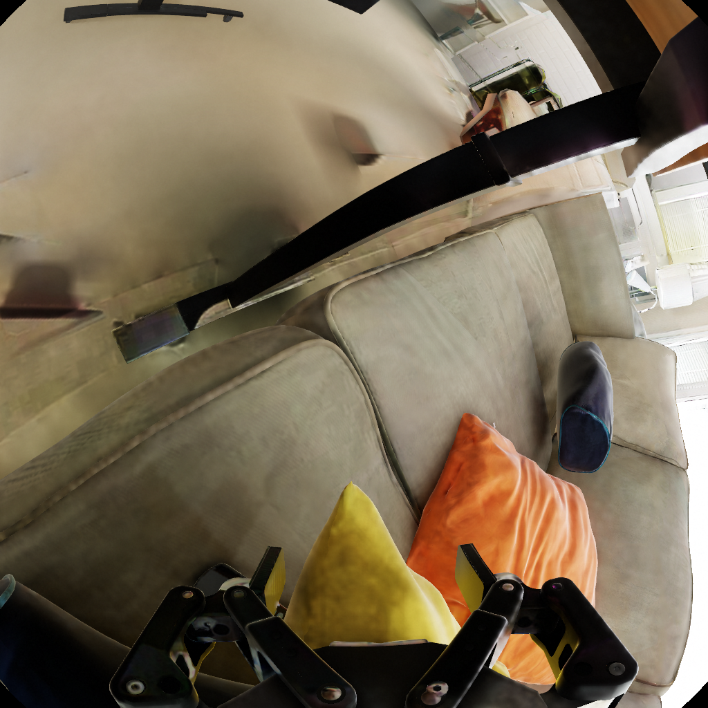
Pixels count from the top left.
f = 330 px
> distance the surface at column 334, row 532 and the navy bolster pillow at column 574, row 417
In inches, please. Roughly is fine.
23 inches
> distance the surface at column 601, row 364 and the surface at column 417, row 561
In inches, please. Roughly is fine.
23 inches
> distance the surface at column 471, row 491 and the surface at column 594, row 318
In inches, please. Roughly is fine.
44 inches
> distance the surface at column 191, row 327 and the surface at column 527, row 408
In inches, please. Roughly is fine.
28 inches
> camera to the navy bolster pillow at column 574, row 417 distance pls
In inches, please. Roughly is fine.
21 inches
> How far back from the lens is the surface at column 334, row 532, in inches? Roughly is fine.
5 inches
